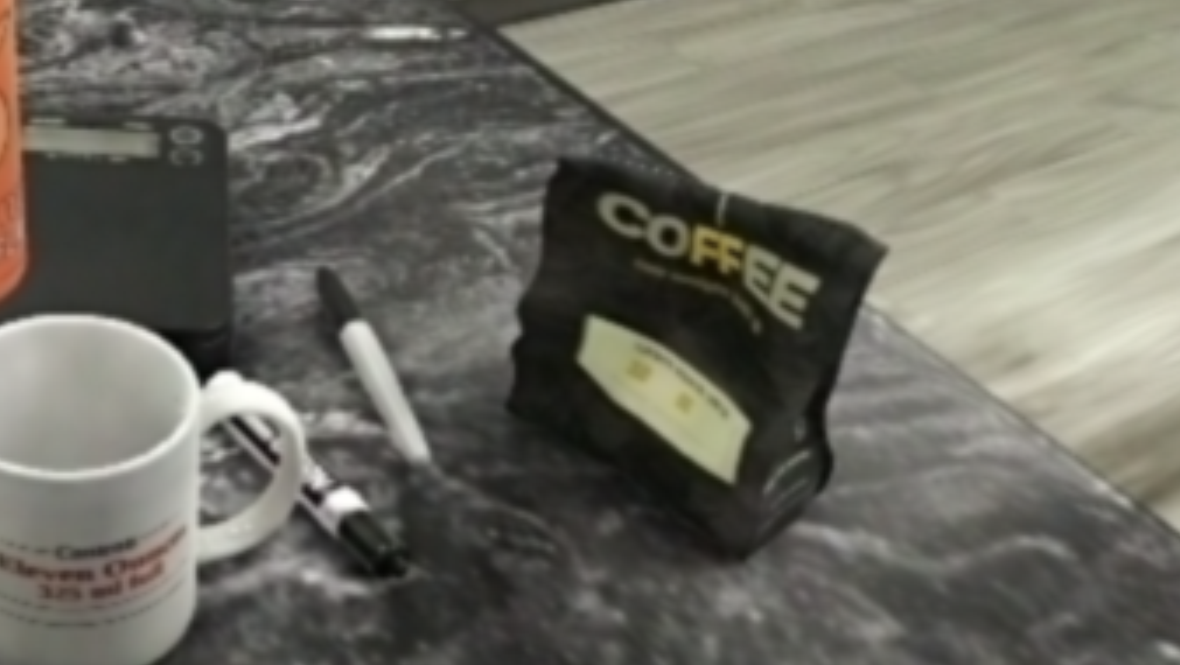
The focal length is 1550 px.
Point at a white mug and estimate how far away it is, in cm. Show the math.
Pixel: (22, 435)
Endpoints: (101, 319), (155, 660)
Size in the image = √((155 - 101)² + (660 - 319)²) = 345 px
Physical size ≈ 11.6 cm
Depth = focal length × physical size / size in the image = 1550 × 11.6 / 345 = 52.1 cm
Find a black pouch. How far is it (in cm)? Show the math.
Pixel: (733, 397)
Endpoints: (518, 319), (829, 398)
Size in the image = √((829 - 518)² + (398 - 319)²) = 321 px
Physical size ≈ 12.5 cm
Depth = focal length × physical size / size in the image = 1550 × 12.5 / 321 = 60.4 cm
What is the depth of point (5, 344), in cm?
50.6
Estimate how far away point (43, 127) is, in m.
0.749
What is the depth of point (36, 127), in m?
0.748
